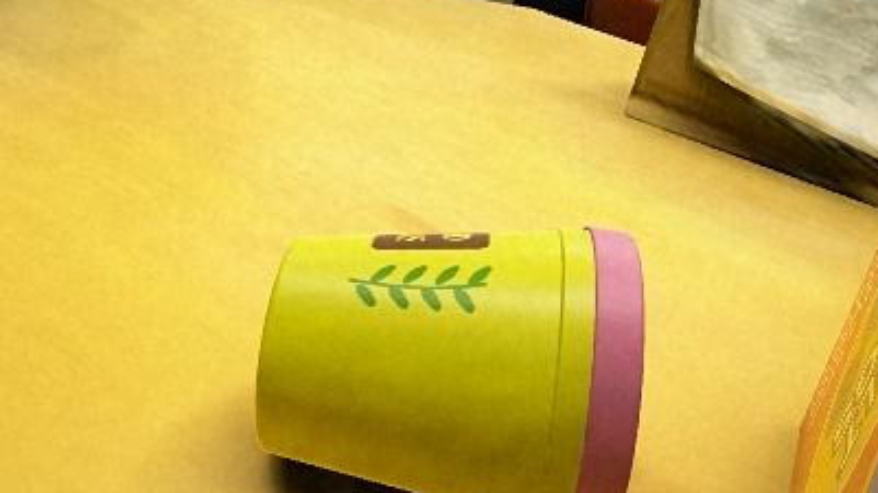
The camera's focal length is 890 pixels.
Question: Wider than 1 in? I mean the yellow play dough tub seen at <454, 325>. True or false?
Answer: true

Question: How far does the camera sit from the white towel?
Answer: 20.2 in

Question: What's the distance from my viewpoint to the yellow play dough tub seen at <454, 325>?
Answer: 5.2 in

